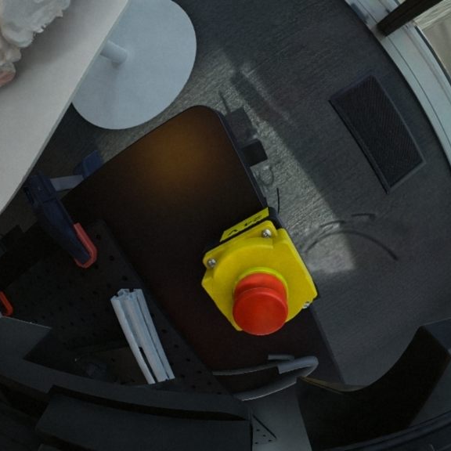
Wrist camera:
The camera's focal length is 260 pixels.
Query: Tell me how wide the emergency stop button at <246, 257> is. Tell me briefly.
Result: About 73 mm.
